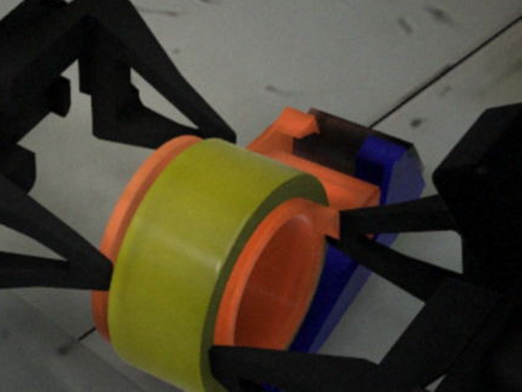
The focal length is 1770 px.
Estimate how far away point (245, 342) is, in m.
0.703
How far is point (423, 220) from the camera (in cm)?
67.4
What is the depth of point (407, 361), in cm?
60.0
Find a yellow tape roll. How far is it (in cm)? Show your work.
Position in the image: (157, 279)
Edge pixels: (143, 371), (261, 155)
Size in pixels = √((261 - 143)² + (371 - 155)²) = 246 px
Actual size ≈ 9.4 cm
Depth = focal length · actual size / size in pixels = 1770 · 9.4 / 246 = 67.6 cm
